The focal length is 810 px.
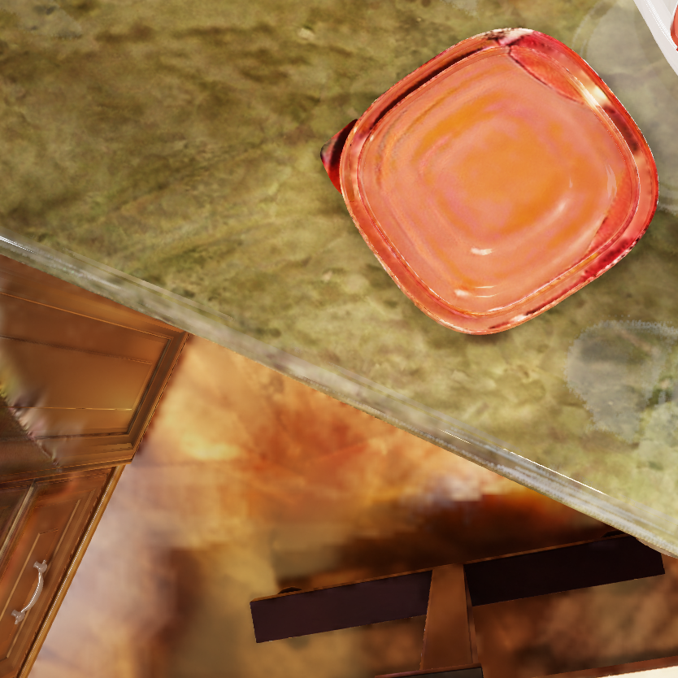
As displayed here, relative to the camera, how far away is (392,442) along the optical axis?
1.38 metres

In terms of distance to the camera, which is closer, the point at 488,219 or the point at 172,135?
the point at 488,219

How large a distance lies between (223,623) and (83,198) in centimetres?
104.6

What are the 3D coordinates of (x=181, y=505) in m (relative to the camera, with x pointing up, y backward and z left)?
(-0.289, -1.415, 0.273)

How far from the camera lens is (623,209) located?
0.46 meters

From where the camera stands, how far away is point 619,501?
445mm

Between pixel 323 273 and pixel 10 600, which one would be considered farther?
pixel 10 600

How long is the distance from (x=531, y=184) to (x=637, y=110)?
7.6 cm

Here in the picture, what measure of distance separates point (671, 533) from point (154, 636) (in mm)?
1152

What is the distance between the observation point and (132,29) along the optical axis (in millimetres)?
515

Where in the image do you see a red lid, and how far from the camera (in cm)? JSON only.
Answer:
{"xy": [440, 183], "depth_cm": 47.1}

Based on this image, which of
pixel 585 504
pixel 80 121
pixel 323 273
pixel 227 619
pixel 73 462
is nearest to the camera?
pixel 585 504

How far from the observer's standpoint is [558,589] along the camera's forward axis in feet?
3.98

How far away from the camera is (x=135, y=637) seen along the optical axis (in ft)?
4.60

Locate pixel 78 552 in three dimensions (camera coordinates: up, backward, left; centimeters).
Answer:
(-37.1, -141.8, 45.2)

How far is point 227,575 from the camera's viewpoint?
4.563 ft

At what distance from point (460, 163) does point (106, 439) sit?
2.830ft

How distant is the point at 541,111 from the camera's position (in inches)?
18.47
